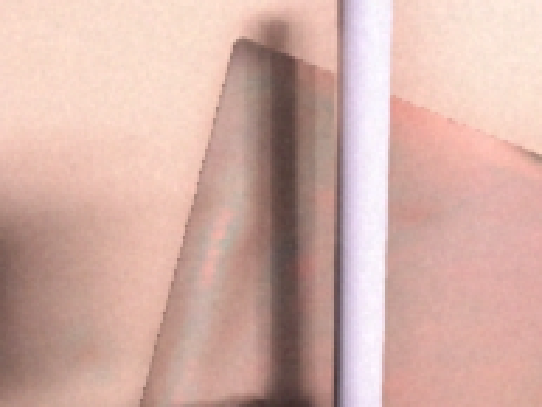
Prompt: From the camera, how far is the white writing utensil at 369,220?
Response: About 7.7 centimetres

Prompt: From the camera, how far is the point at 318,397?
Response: About 11.3 centimetres

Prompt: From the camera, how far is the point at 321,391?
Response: About 11.2 centimetres

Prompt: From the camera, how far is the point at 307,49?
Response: About 10.3 centimetres

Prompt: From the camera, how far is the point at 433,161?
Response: About 10.2 centimetres

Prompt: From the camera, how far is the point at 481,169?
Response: About 10.2 centimetres

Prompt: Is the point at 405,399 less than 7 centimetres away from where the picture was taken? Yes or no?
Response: No

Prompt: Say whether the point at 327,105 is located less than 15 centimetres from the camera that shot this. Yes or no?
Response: Yes

